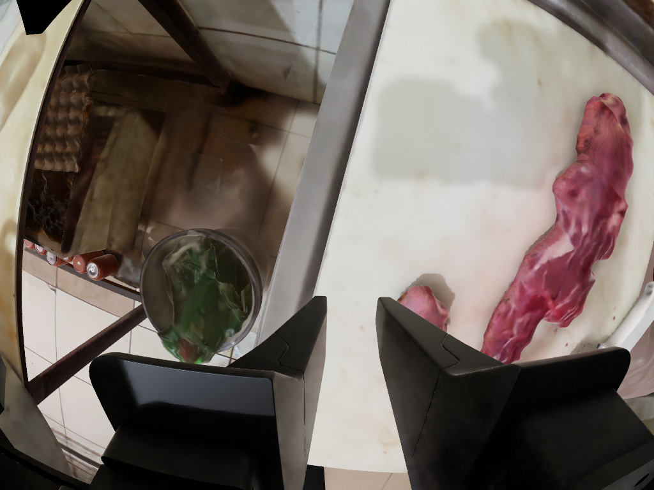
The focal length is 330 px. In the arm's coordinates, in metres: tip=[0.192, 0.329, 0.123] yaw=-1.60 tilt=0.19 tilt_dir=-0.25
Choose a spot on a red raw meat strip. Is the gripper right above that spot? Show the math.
Red raw meat strip: at (589, 210)
Where the gripper would land: (329, 251)
Error right in the image ≈ 0.218 m
Error up in the image ≈ 0.043 m
Image right, in the arm's axes = (cos(yaw), sin(yaw)) = (cos(-1.60), sin(-1.60)) = (-0.029, -1.000)
Image up, in the arm's axes = (-sin(yaw), cos(yaw)) = (1.000, -0.029)
Move = error right * image right + error up * image up = 0.218 * (-0.029, -1.000) + 0.043 * (1.000, -0.029) = (0.037, -0.219) m
Goal = tip + move = (0.192, 0.329) + (0.037, -0.219) = (0.229, 0.110) m
Length of the move = sqrt(0.037^2 + (-0.219)^2) = 0.222 m
Lined up (within 0.02 m)? 0.222 >= 0.02, so no
